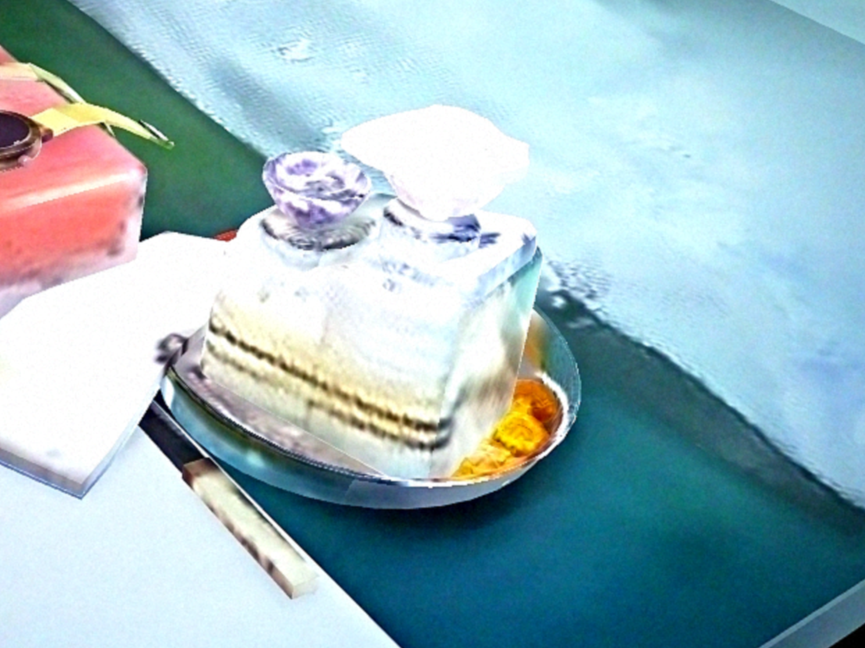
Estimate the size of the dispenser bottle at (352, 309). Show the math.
Real size ≈ 11.6 cm
Opposite edges: (217, 279), (524, 348)
Apparent size = √((524 - 217)² + (348 - 279)²) = 315 px
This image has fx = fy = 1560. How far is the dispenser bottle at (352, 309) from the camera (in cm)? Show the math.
Distance = focal length · real size / apparent size = 1560 · 11.6 / 315 = 57.4 cm
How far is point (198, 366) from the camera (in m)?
0.606
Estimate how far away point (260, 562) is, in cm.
51.5
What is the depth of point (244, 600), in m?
0.500
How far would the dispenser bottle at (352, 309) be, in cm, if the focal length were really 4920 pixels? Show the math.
Distance = focal length · real size / apparent size = 4920 · 11.6 / 315 = 181.2 cm
